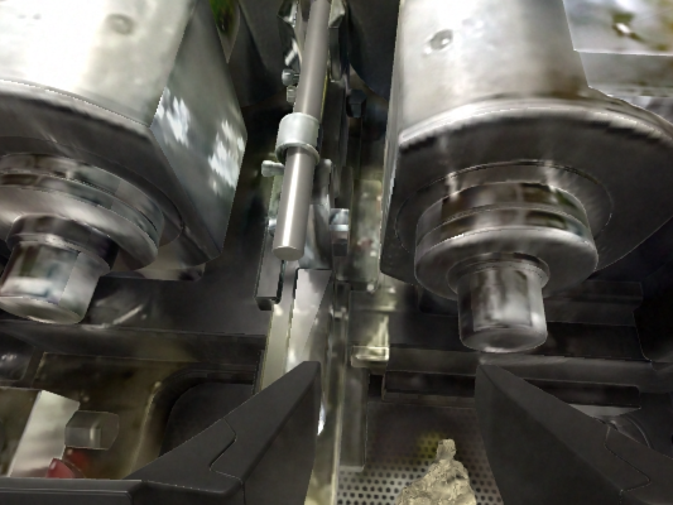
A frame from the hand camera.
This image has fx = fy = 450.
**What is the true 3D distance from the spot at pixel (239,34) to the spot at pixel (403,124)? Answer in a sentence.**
The distance from the spot at pixel (239,34) to the spot at pixel (403,124) is 17.4 cm.

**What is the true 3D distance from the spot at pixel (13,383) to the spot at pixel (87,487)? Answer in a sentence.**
The distance from the spot at pixel (13,383) to the spot at pixel (87,487) is 33.9 cm.

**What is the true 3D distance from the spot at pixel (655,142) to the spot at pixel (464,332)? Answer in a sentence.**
The distance from the spot at pixel (655,142) to the spot at pixel (464,332) is 8.4 cm.

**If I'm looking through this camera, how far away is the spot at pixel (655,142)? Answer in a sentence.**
The spot at pixel (655,142) sits 13.2 cm from the camera.

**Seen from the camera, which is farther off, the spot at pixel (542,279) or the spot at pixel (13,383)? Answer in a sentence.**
Between the spot at pixel (542,279) and the spot at pixel (13,383), the more distant from the lens is the spot at pixel (13,383).

